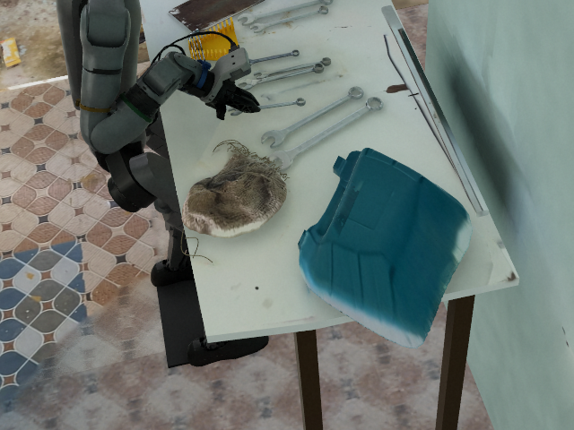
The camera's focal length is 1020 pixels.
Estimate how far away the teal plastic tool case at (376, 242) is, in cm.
169.8
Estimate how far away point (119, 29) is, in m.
1.673
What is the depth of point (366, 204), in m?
1.647
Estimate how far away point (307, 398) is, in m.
1.942
